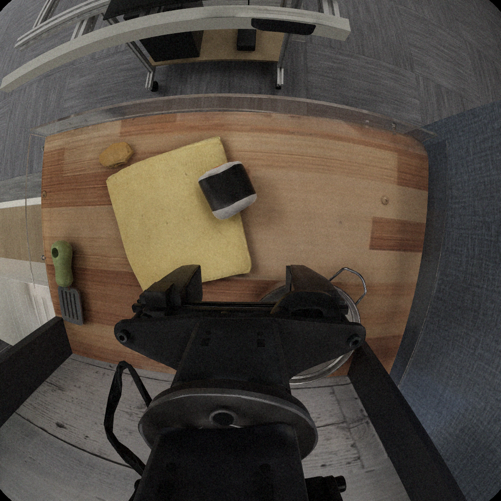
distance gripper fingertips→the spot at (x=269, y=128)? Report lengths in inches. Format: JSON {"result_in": 4.8}
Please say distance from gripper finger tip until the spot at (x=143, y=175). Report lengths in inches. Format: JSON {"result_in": 4.6}
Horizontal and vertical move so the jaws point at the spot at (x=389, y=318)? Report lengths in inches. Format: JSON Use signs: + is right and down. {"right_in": 5.8, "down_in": 2.5}
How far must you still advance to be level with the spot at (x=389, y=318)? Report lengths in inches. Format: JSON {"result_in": 1.9}
